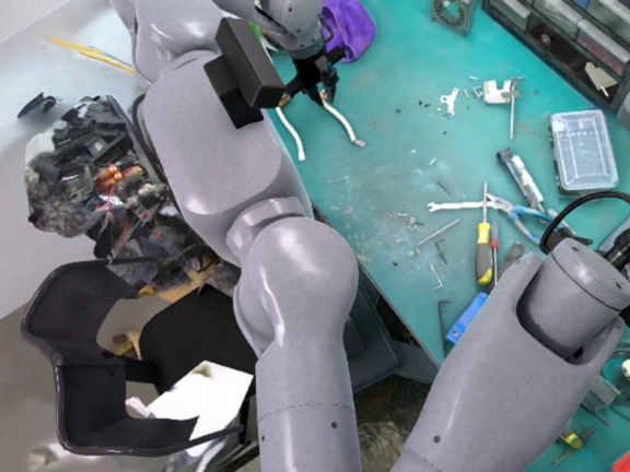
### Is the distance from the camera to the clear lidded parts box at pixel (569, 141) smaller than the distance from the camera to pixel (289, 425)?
no

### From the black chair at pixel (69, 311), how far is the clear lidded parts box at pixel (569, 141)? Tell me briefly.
Straight line: 110.1 cm.

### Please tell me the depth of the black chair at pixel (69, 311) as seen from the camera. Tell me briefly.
129.1 cm from the camera.

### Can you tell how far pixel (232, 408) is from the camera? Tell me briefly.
134.6 cm from the camera.

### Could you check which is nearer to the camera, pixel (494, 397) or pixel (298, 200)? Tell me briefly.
Pixel (494, 397).

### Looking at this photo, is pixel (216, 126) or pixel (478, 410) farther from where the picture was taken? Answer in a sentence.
Pixel (216, 126) is the farther one.

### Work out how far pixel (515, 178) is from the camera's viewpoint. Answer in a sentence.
The depth is 108.1 cm.

